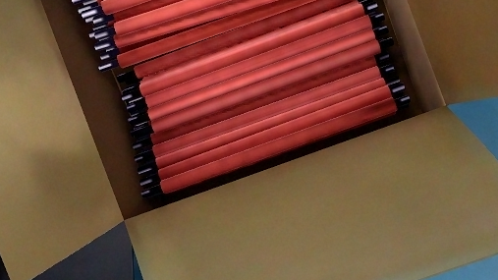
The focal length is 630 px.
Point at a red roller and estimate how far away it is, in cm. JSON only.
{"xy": [331, 32], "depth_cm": 60.3}
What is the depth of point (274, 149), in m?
0.584
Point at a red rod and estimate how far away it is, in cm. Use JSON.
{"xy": [232, 135], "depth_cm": 60.2}
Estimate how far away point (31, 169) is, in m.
0.524
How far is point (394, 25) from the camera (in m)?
0.630
